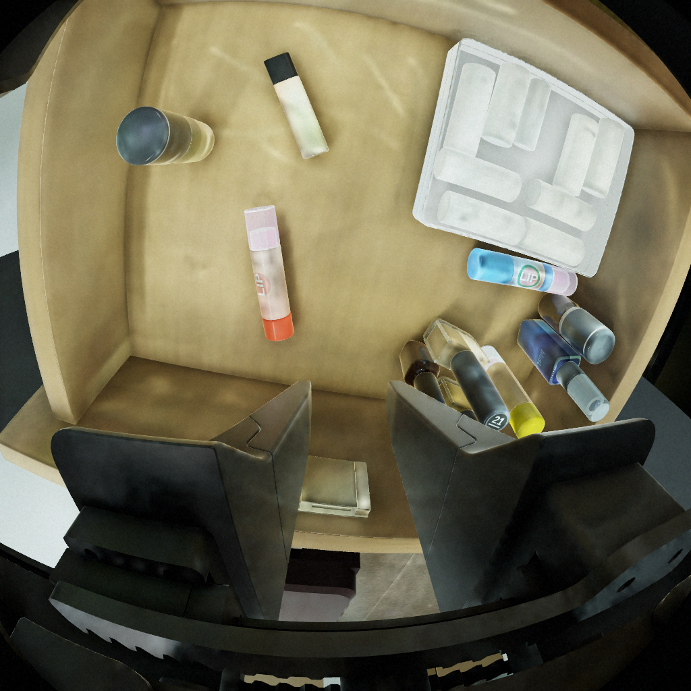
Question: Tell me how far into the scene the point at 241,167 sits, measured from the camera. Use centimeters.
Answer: 16

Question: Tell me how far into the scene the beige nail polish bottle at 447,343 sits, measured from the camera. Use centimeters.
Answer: 18

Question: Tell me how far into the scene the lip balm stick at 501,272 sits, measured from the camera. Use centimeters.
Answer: 17

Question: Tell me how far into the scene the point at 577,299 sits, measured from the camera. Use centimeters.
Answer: 19

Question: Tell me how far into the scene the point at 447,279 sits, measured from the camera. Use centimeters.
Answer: 19

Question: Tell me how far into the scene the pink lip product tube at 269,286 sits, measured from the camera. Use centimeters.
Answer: 17

